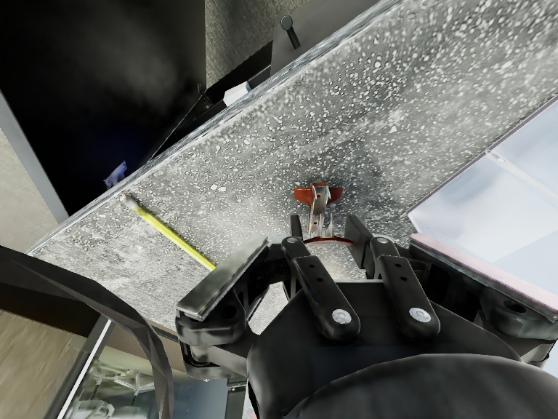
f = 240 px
(1) Compared with the surface at (65, 164), is the yellow pencil at (142, 214) farther from the camera? Write 1 for yes and 0 for no.
Solution: 0
(2) Let me know the depth of the surface at (167, 58).
Solution: 485 mm
(3) How far away from the viewer does the surface at (387, 286) sit?
Solution: 93 mm
(4) Does the surface at (400, 289) or the surface at (133, 302) sit farther from the camera?
Solution: the surface at (133, 302)
(5) Is it the surface at (337, 84) or the surface at (442, 249) that's closer to the camera?
Solution: the surface at (442, 249)
(6) How far is the surface at (65, 164) away from the yellow pencil at (142, 214)?
Solution: 133 mm
